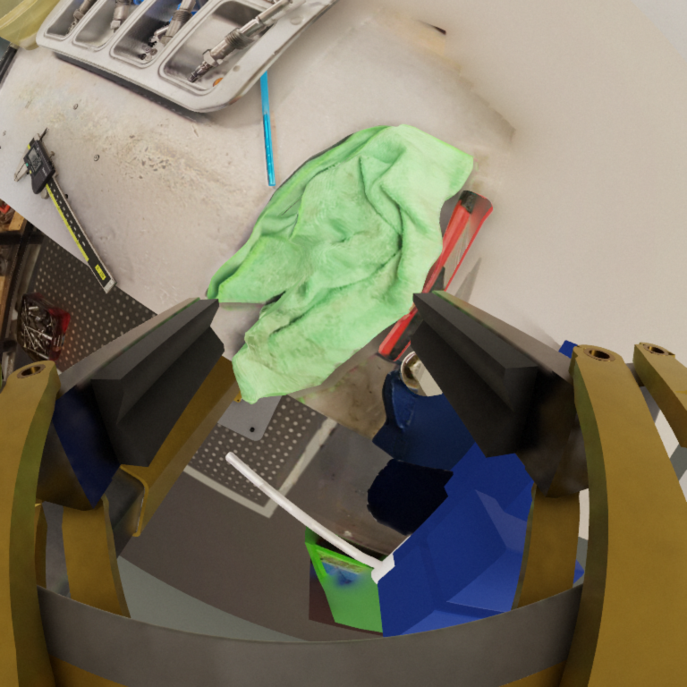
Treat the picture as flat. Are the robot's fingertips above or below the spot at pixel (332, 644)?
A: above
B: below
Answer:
A
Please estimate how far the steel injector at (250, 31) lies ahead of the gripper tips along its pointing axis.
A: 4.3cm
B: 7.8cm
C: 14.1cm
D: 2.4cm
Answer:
C
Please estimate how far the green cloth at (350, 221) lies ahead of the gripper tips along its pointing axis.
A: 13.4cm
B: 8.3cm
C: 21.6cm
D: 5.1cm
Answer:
A
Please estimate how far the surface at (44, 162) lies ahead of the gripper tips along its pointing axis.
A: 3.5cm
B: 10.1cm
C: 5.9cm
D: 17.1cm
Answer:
D
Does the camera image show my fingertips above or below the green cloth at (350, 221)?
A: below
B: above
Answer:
A
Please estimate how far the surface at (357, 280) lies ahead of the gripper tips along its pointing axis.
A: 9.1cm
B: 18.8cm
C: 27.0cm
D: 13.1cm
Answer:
D
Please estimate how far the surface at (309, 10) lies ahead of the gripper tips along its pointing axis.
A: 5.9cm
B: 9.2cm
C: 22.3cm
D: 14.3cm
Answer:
D
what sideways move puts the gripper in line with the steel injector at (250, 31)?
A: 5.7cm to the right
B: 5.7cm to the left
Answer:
B
